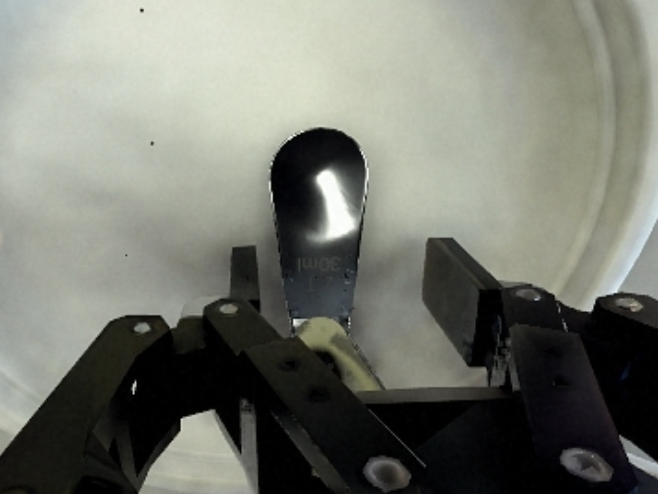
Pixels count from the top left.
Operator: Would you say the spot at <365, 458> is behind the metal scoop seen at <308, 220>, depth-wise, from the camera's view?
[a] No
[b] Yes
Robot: a
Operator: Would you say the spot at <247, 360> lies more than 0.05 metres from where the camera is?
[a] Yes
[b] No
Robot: a
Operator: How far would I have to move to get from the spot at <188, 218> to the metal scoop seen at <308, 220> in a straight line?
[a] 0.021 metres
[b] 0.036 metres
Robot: b
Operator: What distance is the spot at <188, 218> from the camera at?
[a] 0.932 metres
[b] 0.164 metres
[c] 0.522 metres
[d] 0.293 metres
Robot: b
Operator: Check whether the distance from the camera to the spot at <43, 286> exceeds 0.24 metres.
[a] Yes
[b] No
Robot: b
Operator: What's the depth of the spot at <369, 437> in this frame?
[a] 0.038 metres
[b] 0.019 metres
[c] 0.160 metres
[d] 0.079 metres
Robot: d
